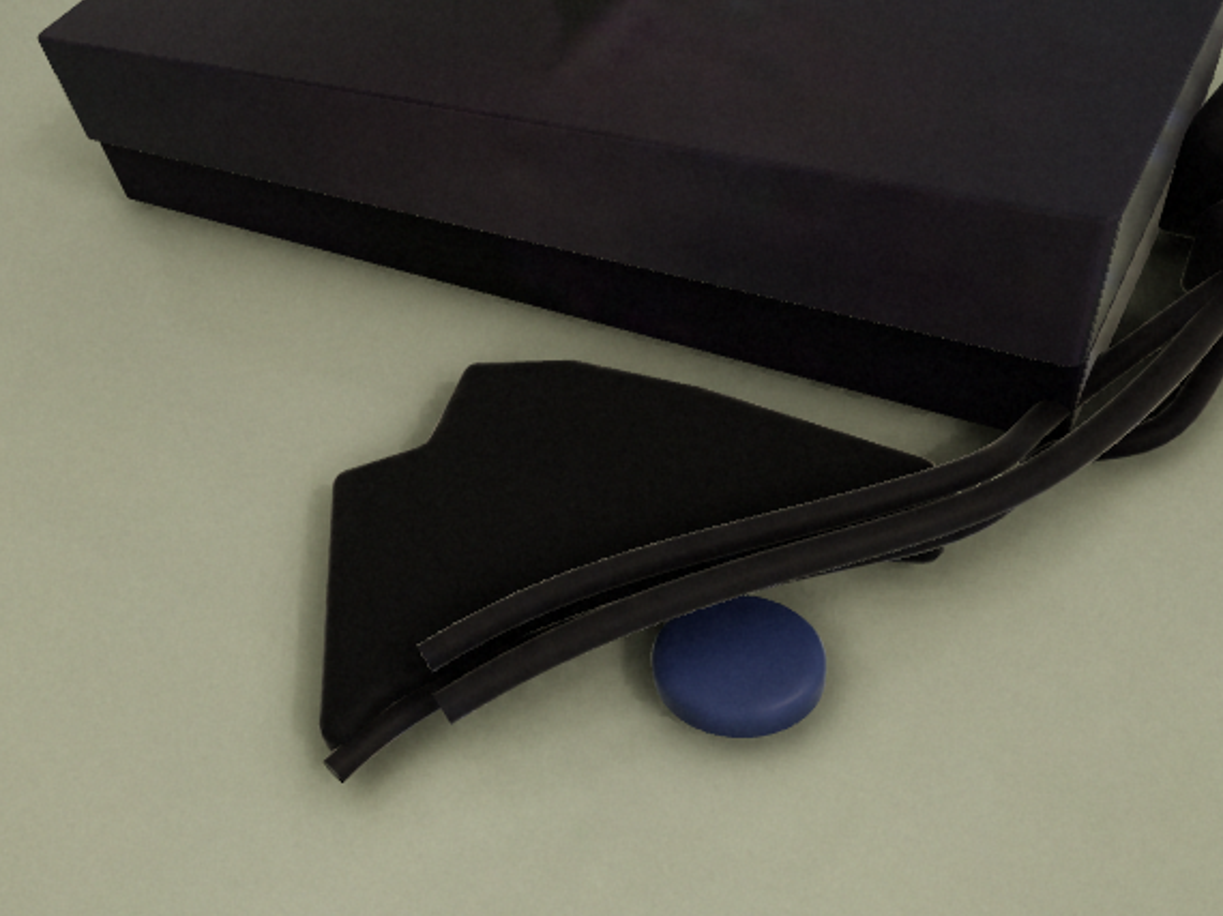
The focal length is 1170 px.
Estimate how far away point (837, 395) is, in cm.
26.7
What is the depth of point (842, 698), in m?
0.220
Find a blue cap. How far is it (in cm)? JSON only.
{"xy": [760, 689], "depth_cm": 21.4}
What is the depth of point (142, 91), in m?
0.335
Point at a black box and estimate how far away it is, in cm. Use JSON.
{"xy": [623, 43], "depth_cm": 26.9}
